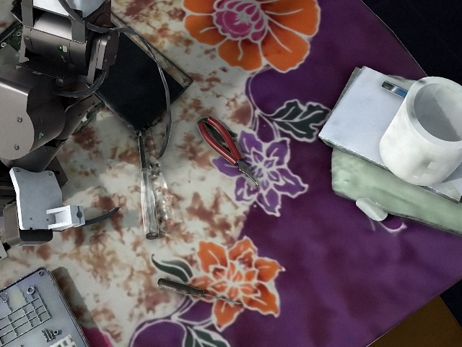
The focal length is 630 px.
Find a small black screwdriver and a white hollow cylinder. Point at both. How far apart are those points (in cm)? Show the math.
Small black screwdriver: pixel (187, 289), depth ≈ 68.1 cm
White hollow cylinder: pixel (425, 121), depth ≈ 72.0 cm
Offset in the image plane ≈ 32.8 cm
Depth offset = 72.0 - 68.1 = 3.9 cm
Distance = √(offset in the image plane² + depth offset²) = √(32.8² + 3.9²) = 33.0 cm
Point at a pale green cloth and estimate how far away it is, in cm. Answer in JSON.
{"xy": [378, 191], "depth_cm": 72.3}
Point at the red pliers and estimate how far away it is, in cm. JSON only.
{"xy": [238, 158], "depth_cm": 74.1}
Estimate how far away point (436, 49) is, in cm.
169.3
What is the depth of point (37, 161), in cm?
65.1
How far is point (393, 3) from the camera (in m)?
1.752
